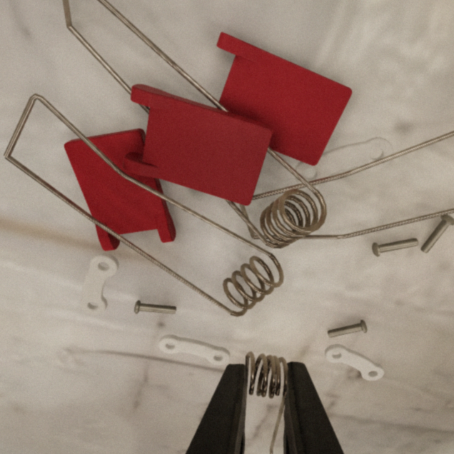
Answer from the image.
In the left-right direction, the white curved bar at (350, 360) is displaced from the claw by 2.5 centimeters to the right.
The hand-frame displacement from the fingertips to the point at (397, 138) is 2.8 centimeters to the right, 6.5 centimeters up and 0.9 centimeters forward.
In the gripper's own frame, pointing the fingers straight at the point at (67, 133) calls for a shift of 4.3 centimeters to the left and 6.6 centimeters up.
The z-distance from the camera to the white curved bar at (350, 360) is 10.3 centimeters.
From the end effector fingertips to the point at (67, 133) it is 7.9 centimeters.
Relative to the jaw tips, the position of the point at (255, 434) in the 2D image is lower.
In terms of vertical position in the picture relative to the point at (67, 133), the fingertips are further down.
